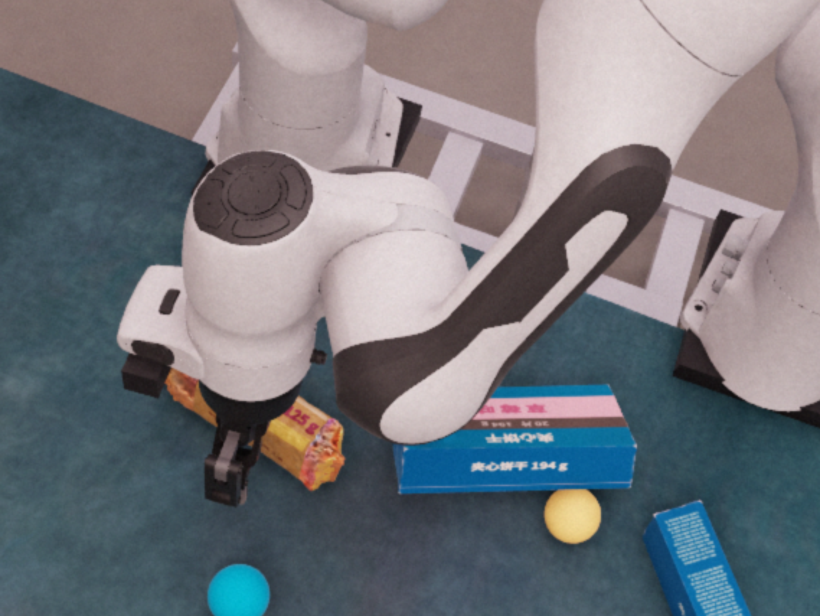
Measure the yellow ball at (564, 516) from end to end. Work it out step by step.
Real size ≈ 4.9 cm
Opposite edges: (544, 516), (600, 516)
Size in the image = 600 - 544 = 56 px
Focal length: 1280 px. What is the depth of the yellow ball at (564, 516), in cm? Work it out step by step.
Distance = focal length · real size / size in the image = 1280 · 4.9 / 56 = 112.0 cm
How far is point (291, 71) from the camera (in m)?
1.07
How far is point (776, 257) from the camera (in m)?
1.11
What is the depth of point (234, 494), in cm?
94.3
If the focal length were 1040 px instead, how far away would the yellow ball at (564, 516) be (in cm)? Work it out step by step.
Distance = focal length · real size / size in the image = 1040 · 4.9 / 56 = 91.0 cm
